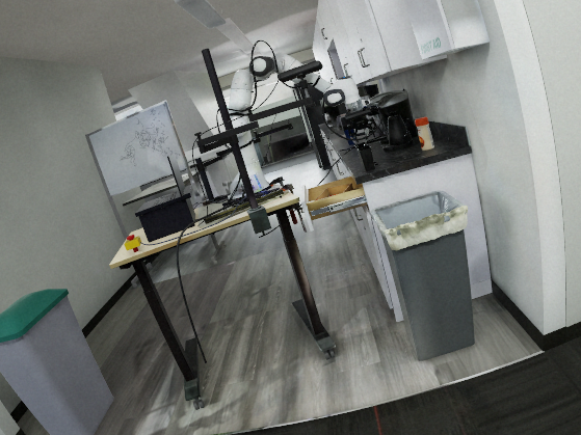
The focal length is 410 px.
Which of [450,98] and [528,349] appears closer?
[528,349]

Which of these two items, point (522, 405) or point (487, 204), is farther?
point (487, 204)

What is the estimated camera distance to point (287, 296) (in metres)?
2.976

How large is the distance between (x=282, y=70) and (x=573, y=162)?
4.556 ft

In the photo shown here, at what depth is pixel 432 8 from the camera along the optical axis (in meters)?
1.363

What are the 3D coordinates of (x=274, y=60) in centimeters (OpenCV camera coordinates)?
(-7.7, -76.8, 191.1)

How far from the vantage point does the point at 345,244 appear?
3630 millimetres

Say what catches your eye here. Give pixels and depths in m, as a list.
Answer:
- black box (173,221): 1.877 m
- black kettle (401,131): 2.324 m
- compost bin (37,342): 1.740 m
- trash can (434,219): 1.558 m

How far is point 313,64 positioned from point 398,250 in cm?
80.7

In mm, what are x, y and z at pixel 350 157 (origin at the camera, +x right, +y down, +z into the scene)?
(387, -389, 2607)

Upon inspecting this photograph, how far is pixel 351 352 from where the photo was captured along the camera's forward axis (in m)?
2.065

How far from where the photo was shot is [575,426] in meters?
1.093

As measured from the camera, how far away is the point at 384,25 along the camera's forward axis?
5.886 ft

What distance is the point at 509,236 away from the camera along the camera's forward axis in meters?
1.703

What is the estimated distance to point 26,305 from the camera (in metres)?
1.825

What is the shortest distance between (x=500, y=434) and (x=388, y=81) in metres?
2.886

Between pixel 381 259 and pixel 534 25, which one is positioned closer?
pixel 534 25

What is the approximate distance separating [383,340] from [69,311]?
5.795ft
